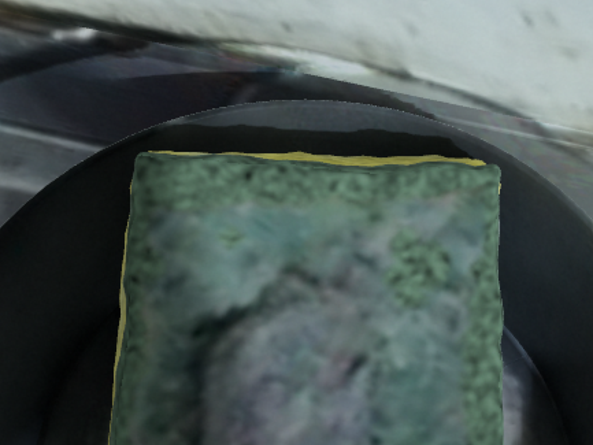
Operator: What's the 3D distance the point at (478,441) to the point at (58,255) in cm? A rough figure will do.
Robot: roughly 10 centimeters
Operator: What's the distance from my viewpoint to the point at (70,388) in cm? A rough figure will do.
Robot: roughly 22 centimeters
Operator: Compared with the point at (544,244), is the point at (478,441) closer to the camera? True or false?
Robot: true
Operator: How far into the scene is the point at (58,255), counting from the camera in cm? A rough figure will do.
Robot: roughly 21 centimeters
